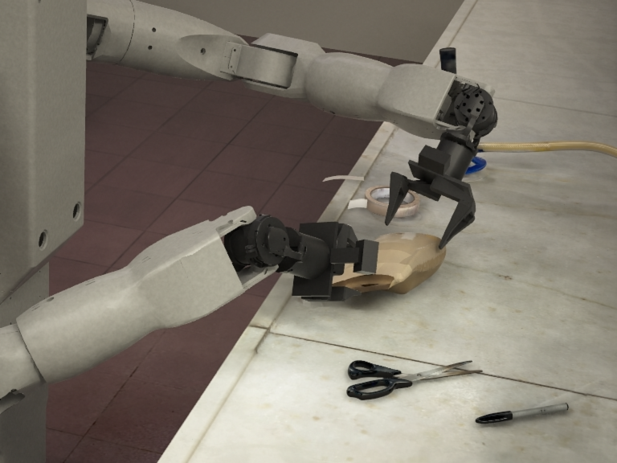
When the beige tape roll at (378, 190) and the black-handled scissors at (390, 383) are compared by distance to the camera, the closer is the black-handled scissors.
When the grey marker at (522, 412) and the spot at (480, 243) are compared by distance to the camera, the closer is the grey marker at (522, 412).
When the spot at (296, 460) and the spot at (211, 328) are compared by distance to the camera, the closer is the spot at (296, 460).
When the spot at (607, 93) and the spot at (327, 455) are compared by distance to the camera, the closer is the spot at (327, 455).
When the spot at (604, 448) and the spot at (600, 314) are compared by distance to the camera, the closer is the spot at (604, 448).
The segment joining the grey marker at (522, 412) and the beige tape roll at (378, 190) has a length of 0.7m.
